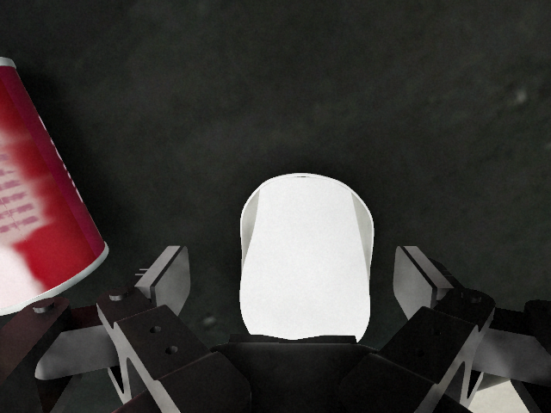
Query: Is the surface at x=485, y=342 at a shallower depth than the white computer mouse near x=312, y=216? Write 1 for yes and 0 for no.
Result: 1
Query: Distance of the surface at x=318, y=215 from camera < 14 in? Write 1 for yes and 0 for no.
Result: 1
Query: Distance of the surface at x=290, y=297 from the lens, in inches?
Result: about 5.8 in
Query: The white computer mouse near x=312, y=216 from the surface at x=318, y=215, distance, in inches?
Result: about 0.1 in
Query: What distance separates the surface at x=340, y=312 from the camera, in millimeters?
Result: about 154 mm
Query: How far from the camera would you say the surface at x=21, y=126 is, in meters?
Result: about 0.132 m
